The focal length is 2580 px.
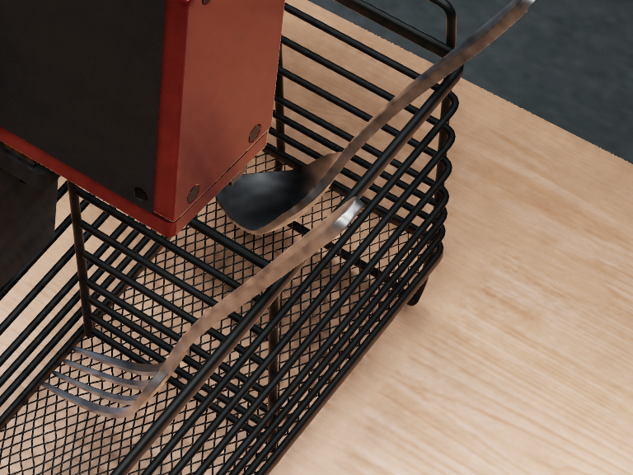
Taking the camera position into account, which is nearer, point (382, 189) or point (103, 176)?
point (103, 176)

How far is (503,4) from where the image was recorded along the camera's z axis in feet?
5.86

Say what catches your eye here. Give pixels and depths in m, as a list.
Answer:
- fork (281, 267): 0.688 m
- spoon (256, 210): 0.850 m

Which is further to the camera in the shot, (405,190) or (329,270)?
(329,270)

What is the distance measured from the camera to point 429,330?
0.87m

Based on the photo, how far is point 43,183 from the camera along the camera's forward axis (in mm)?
671

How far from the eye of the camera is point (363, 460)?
0.84 metres

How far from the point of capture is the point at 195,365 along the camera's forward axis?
2.603ft

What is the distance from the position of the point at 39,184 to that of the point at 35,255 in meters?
0.07

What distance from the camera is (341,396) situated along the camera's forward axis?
0.85 m

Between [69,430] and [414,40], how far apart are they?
0.587 ft

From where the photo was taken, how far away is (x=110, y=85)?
0.62 meters

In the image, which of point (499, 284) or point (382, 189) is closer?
point (382, 189)

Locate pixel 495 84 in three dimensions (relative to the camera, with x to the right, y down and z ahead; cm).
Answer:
(12.1, -10.3, 174.5)

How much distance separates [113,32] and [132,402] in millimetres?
211

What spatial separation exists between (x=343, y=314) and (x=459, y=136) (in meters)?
0.11

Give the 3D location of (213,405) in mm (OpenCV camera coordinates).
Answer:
(-32, 52, 806)

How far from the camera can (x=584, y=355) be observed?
2.827 ft
